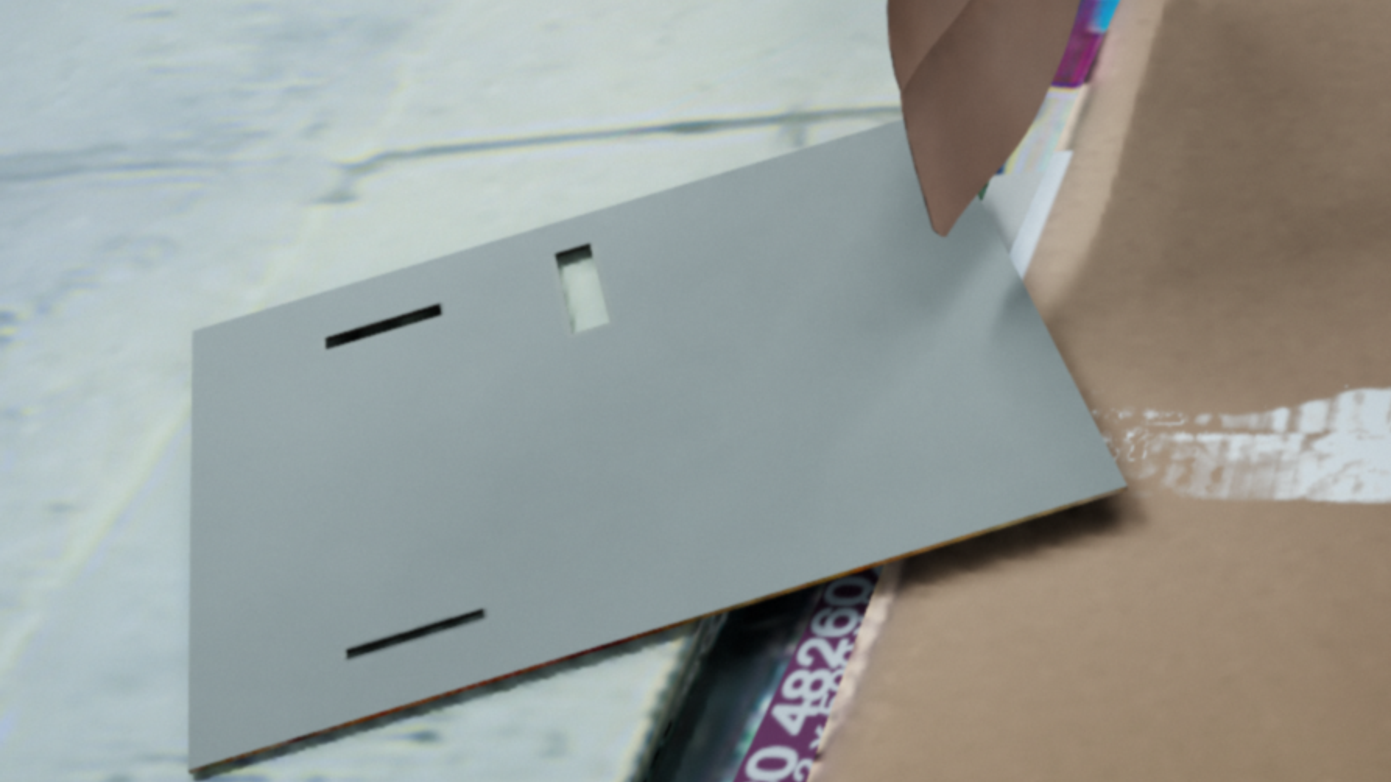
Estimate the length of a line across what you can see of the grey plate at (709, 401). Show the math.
Real size ~ 21.1 cm
Opposite edges: (190, 552), (1030, 298)
Size in pixels = sqrt((1030 - 190)**2 + (552 - 298)**2) = 878 px
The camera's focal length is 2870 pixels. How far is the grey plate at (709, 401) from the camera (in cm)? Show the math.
Distance from the camera = focal length * real size / size in pixels = 2870 * 21.1 / 878 = 69.0 cm
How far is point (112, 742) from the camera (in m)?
0.64
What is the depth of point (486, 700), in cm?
61.7
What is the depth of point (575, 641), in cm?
62.1
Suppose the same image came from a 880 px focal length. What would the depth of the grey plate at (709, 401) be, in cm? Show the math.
Distance from the camera = focal length * real size / size in pixels = 880 * 21.1 / 878 = 21.1 cm
